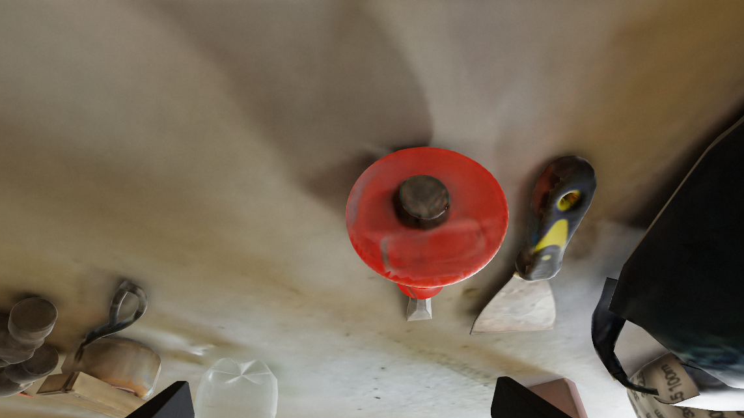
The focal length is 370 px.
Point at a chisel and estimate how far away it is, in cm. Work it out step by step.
Position in the image: (459, 219)
Endpoints: (368, 266), (492, 174)
Apparent size = √((492 - 368)² + (266 - 174)²) = 154 px
Physical size ≈ 7.6 cm
Distance = focal length · physical size / apparent size = 370 · 7.6 / 154 = 18.3 cm
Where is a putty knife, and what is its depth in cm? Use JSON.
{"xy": [571, 177], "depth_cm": 20.0}
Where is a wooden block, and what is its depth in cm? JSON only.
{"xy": [52, 389], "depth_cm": 31.6}
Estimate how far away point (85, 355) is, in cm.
34.6
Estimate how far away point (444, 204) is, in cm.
16.9
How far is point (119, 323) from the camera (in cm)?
32.7
